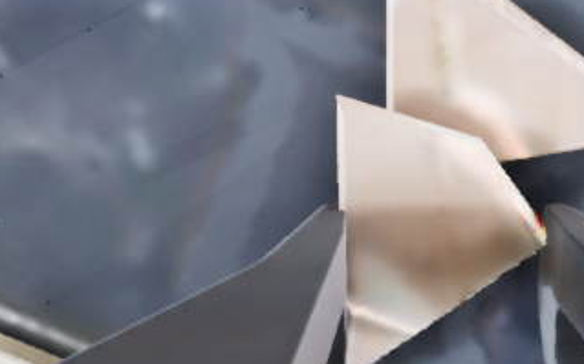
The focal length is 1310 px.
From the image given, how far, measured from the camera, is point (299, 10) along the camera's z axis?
0.153m

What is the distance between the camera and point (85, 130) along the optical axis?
16.2cm

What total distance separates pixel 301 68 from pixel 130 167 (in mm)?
25

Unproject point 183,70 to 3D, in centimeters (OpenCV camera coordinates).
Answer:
(-1.3, -1.3, 15.8)

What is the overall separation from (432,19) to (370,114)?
13mm

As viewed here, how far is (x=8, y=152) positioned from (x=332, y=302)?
0.053 meters

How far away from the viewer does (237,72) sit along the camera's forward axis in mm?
157

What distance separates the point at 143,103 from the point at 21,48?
1.6 centimetres

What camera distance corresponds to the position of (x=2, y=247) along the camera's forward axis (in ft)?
0.564

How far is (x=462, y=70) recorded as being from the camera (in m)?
0.152

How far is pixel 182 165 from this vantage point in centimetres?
16.4

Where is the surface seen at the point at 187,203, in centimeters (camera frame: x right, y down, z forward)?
(-1.3, 0.3, 16.7)

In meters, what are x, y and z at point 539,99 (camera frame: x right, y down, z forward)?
(0.029, -0.010, 0.153)

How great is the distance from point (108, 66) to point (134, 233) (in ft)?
0.077

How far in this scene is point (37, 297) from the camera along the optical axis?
0.576 feet

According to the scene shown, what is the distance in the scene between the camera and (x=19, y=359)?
176 millimetres

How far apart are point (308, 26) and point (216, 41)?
11mm

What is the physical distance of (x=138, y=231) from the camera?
0.556ft
